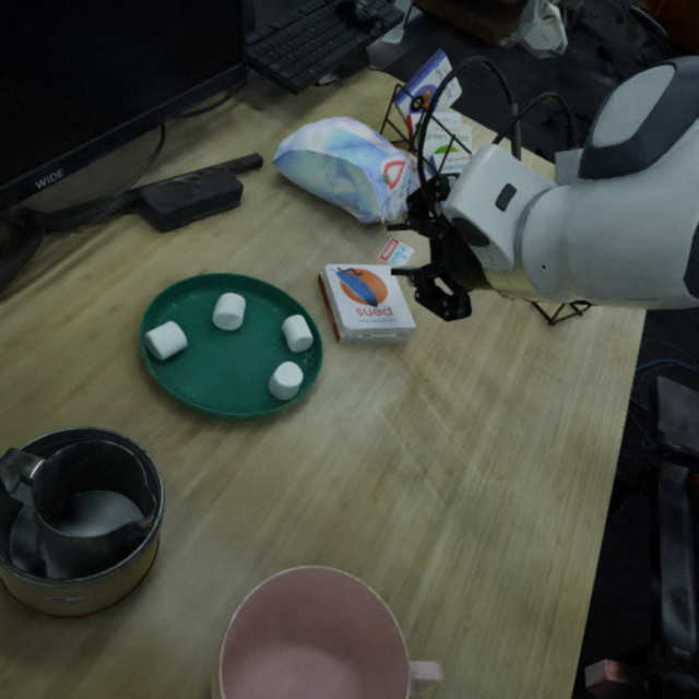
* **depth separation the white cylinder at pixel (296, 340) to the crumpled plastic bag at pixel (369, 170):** 0.110 m.
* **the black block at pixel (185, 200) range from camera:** 0.720 m.
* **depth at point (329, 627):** 0.485 m.
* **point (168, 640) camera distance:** 0.459 m.
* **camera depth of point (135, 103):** 0.684 m.
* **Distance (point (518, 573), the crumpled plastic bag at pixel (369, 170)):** 0.482 m.
